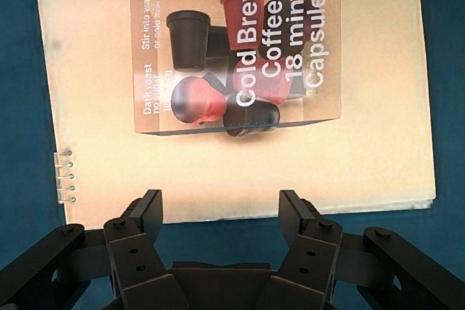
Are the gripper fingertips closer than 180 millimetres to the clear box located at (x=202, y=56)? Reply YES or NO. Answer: YES.
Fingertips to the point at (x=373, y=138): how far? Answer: 139 millimetres from the fingertips.
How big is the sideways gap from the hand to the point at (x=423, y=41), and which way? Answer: Maybe 153 millimetres to the right.
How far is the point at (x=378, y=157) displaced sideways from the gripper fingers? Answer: 122 millimetres to the right or so.
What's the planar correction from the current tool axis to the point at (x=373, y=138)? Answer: Move 118 millimetres to the right and 27 millimetres up.
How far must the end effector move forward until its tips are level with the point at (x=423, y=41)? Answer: Around 83 millimetres to go.
